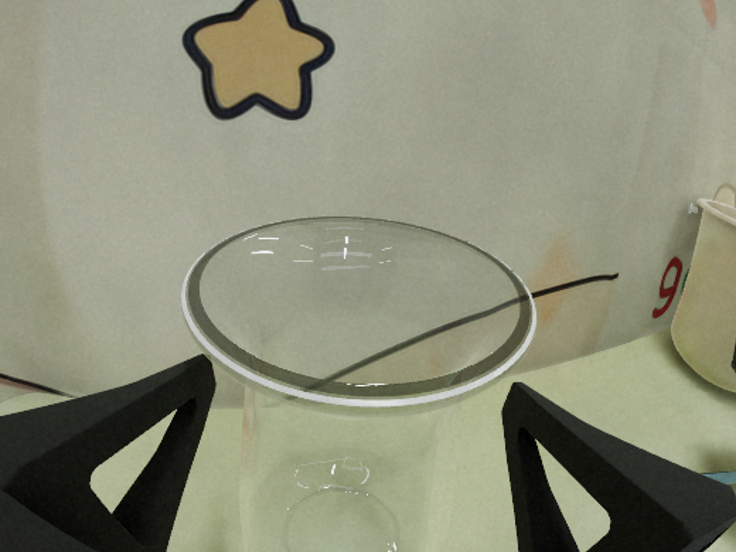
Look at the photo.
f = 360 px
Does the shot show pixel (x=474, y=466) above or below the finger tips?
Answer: Below.
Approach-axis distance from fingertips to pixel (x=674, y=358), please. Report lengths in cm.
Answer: 17.1 cm.
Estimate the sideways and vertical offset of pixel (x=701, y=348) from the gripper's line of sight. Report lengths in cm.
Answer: Right by 36.2 cm / down by 12.8 cm.
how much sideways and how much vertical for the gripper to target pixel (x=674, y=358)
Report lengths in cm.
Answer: Right by 36.0 cm / down by 16.2 cm.
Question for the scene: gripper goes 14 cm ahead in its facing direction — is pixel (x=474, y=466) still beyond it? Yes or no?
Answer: No.
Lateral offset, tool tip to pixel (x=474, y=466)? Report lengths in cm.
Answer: Right by 7.4 cm.
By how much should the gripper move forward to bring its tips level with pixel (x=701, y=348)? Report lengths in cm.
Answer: 14.0 cm.
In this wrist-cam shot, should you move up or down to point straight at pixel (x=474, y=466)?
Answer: Down.
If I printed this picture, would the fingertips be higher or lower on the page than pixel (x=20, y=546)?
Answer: Higher.
